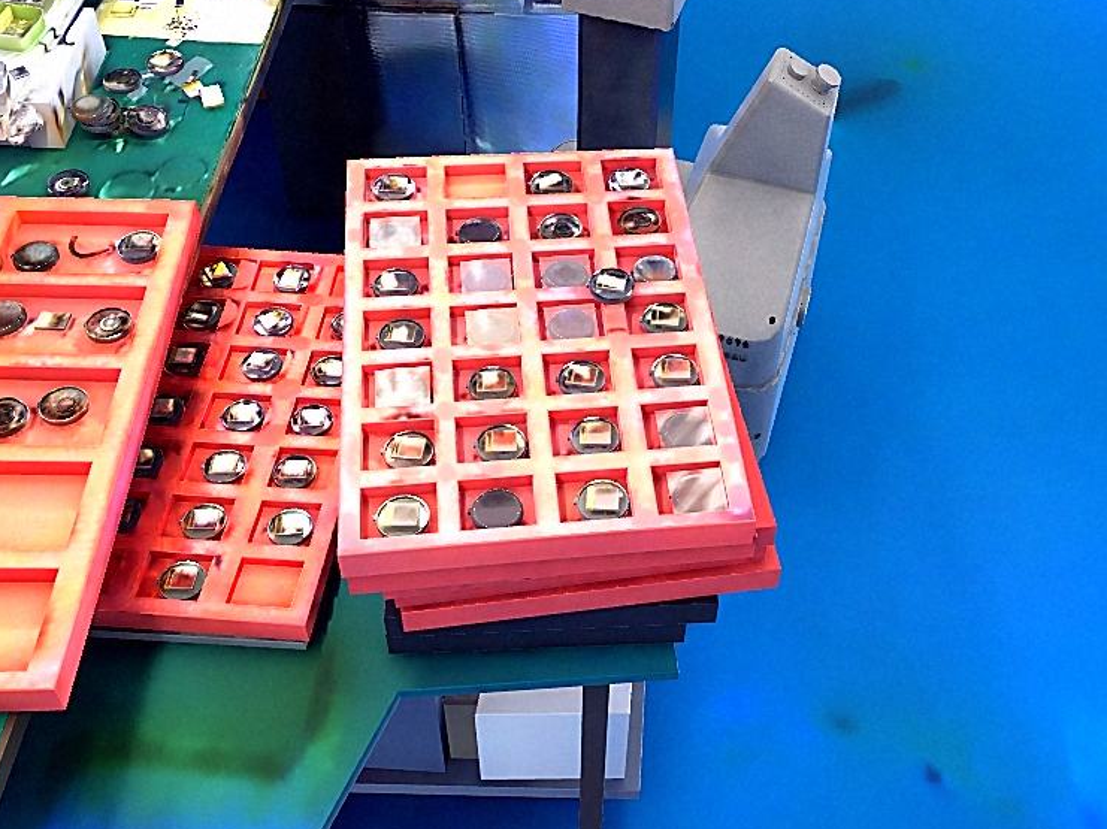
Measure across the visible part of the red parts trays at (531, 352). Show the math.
Physical size ≈ 34.8 cm
Edges: (342, 369), (716, 337)
Size in pixels = √((716 - 342)² + (369 - 337)²) = 375 px
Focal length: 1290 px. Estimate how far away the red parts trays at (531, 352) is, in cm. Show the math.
Depth = focal length · physical size / size in pixels = 1290 · 34.8 / 375 = 119.7 cm
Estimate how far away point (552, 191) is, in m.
1.37
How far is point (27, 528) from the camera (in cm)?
110.5
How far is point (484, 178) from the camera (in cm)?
138.5
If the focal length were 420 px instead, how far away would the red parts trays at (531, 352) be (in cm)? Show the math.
Depth = focal length · physical size / size in pixels = 420 · 34.8 / 375 = 39.0 cm
